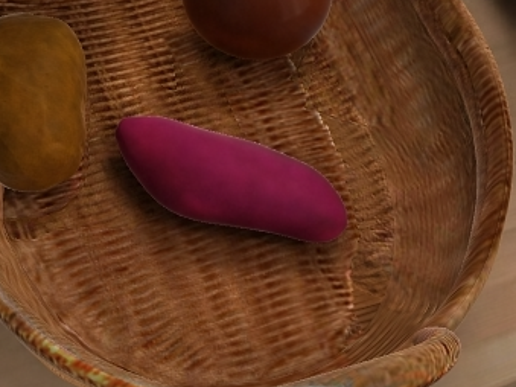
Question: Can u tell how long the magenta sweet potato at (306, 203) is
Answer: 4.3 inches

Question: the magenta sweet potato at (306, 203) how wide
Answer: 1.7 inches

